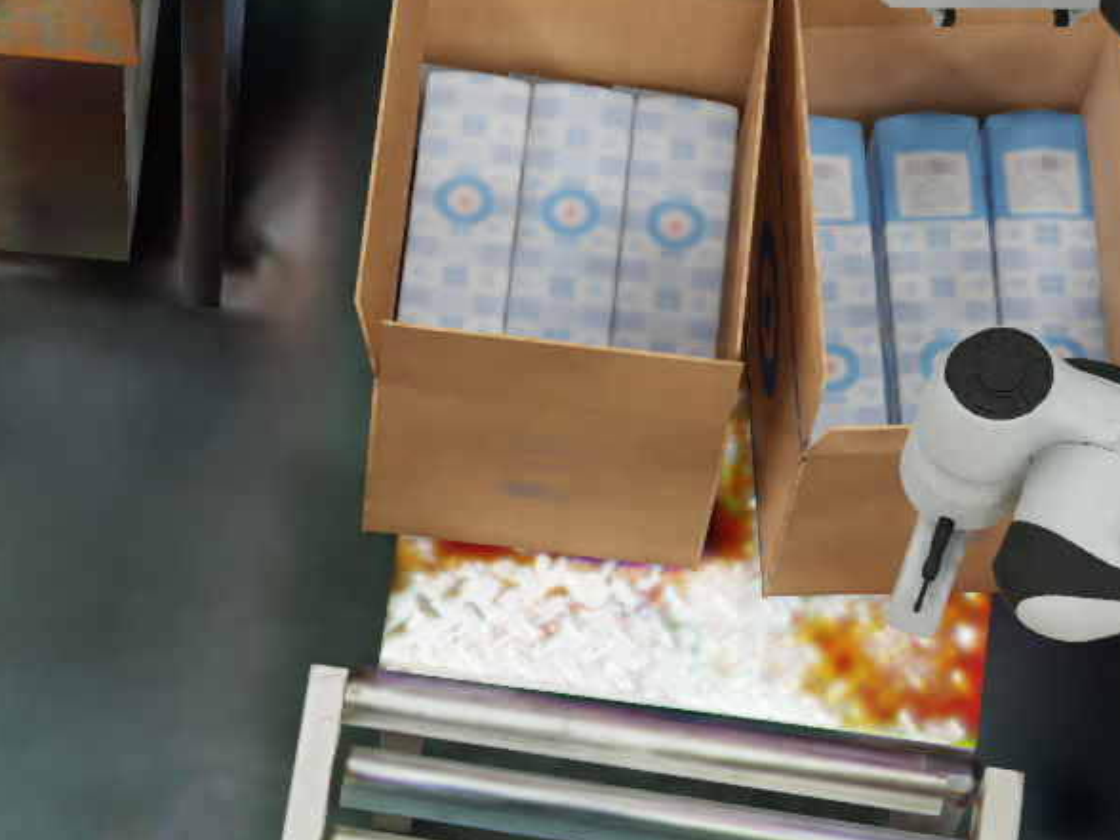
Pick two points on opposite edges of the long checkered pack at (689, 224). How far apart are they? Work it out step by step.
Real span ≈ 8.8 cm
Edges: (623, 218), (729, 228)
Span in the image = √((729 − 623)² + (228 − 218)²) = 106 px
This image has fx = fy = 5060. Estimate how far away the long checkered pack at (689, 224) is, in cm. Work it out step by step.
Depth = focal length × real span ÷ span in the image = 5060 × 8.8 ÷ 106 = 420.1 cm
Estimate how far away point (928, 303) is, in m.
4.182
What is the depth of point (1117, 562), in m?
3.311
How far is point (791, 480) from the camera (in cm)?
403.9
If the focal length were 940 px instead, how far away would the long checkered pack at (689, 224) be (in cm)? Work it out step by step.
Depth = focal length × real span ÷ span in the image = 940 × 8.8 ÷ 106 = 78.0 cm
